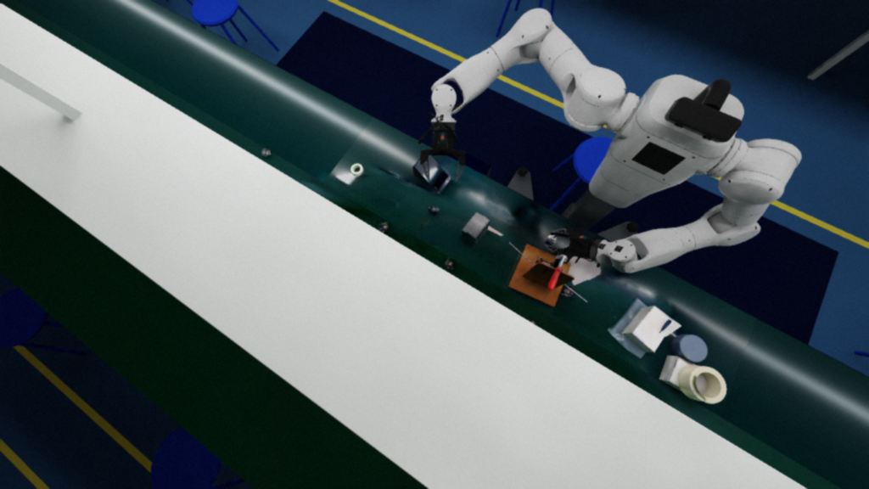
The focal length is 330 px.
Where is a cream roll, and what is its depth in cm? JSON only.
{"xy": [684, 379], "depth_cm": 105.6}
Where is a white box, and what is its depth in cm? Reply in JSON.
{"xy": [669, 367], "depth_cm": 111.9}
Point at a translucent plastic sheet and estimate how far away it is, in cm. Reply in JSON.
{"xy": [634, 311], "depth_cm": 120.3}
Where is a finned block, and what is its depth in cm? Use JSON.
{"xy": [480, 221], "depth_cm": 120.5}
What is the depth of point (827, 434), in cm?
107.1
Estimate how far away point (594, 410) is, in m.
0.64
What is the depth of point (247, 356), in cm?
123.1
